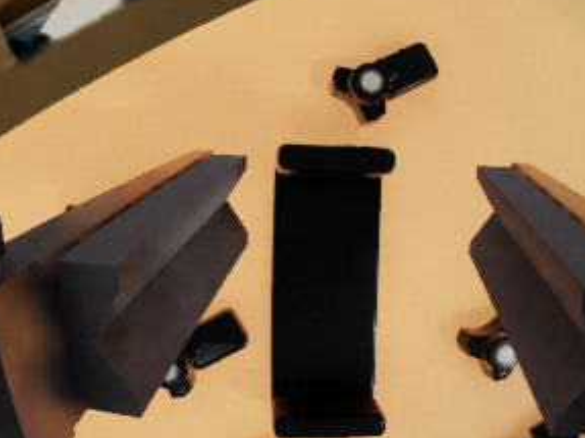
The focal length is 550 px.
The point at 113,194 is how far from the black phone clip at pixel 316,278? Approximately 8.1 centimetres
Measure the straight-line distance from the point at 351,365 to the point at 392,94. Approximately 7.7 centimetres
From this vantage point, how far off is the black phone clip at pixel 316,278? Approximately 14.9 centimetres
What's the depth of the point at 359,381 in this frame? Approximately 15.1 centimetres
